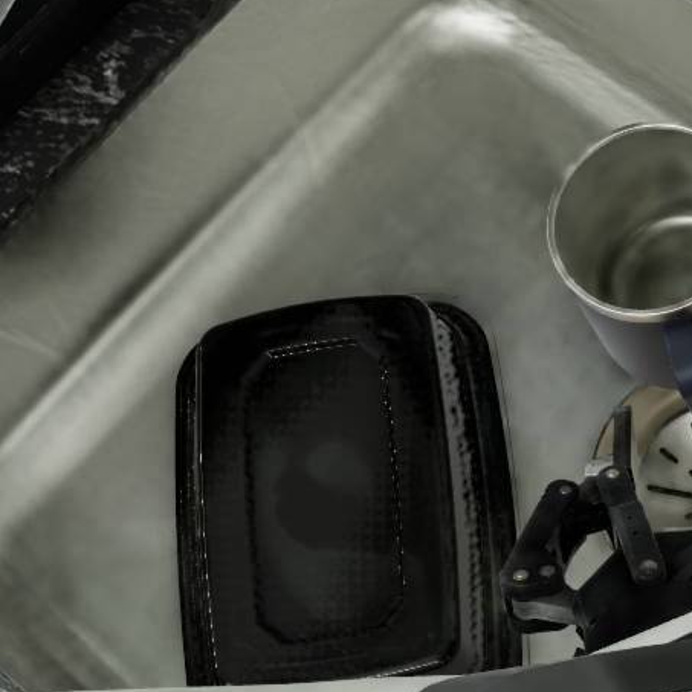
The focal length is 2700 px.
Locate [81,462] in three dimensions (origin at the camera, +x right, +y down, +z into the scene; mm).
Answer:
(-123, 54, 1268)

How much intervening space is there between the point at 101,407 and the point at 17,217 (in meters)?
0.138

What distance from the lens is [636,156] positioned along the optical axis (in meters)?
1.171

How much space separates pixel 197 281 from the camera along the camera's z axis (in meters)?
1.286

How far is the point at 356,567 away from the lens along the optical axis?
3.798 ft

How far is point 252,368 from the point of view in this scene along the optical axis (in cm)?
120.6

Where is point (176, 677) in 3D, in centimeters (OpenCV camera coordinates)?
(-7.6, 14.8, 121.1)

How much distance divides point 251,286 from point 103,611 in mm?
170

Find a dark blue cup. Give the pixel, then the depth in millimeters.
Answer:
(627, 226), 1217 millimeters

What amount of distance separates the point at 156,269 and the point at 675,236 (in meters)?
0.247

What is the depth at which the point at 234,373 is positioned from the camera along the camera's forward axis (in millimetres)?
1207

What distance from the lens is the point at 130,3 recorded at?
1.193m

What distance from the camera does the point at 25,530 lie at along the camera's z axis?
4.138 feet

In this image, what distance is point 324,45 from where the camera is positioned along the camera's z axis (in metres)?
1.275

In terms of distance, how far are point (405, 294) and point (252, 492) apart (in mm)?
136
